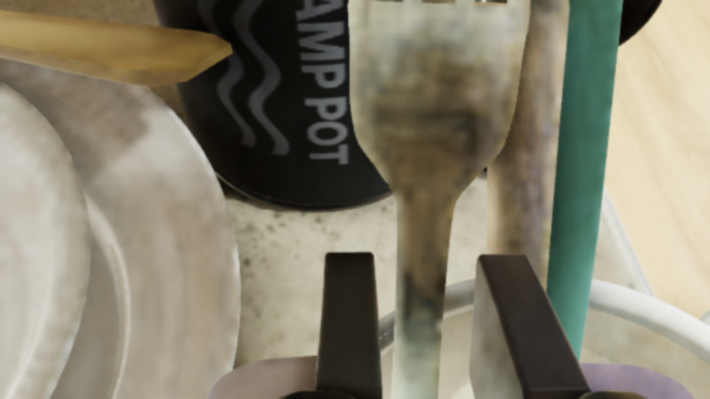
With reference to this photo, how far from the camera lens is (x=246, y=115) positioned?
23.5cm

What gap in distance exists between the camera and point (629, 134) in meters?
1.372

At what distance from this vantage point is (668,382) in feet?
0.284

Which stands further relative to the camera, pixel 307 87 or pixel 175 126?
pixel 175 126

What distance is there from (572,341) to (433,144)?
0.156ft

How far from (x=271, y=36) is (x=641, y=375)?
5.57 inches

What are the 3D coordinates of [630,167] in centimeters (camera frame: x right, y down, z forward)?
(46.3, -5.3, 133.2)

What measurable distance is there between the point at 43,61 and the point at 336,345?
160mm

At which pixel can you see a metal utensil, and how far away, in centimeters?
[415,118], 12.1 centimeters

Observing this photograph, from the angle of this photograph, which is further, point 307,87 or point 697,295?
point 697,295

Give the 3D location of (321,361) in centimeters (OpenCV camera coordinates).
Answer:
(-0.4, 1.8, 8.6)

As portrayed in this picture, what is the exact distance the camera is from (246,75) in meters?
0.220

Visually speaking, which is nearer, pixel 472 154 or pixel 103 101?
pixel 472 154

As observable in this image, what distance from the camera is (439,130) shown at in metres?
0.121

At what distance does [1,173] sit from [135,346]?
7.1 centimetres

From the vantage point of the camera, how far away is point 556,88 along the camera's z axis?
0.122 metres

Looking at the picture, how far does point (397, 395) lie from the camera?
0.427 feet

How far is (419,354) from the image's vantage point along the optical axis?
0.417 feet
